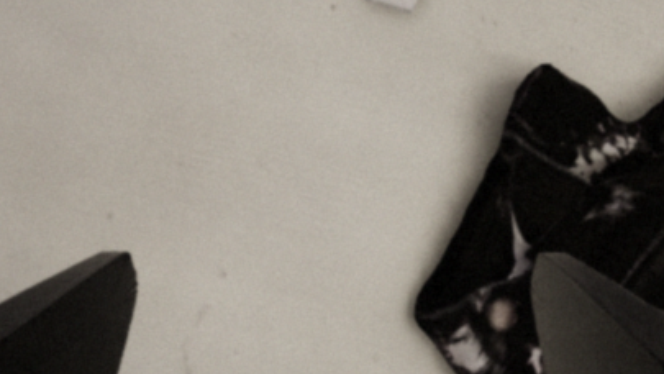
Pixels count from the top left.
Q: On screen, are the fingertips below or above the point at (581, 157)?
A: In the picture, the fingertips are below the point at (581, 157).
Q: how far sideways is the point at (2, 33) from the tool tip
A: It comes to 16.7 cm to the left.
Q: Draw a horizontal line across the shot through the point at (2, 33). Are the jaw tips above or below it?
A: In the shot, the jaw tips are below the point at (2, 33).
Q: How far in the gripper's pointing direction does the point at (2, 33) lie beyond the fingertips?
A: Something like 18.7 cm.
